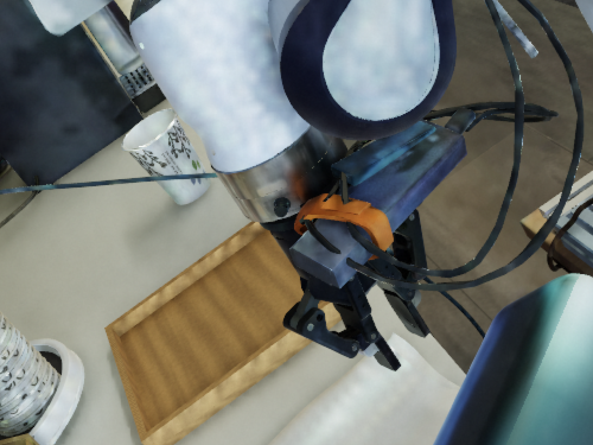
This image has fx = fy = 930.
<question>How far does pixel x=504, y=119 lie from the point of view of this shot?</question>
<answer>738 mm</answer>
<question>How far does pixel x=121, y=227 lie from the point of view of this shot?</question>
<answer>1347 mm</answer>
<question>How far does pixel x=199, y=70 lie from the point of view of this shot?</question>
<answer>577 mm</answer>
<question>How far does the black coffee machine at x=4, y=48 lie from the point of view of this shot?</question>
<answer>1502 mm</answer>
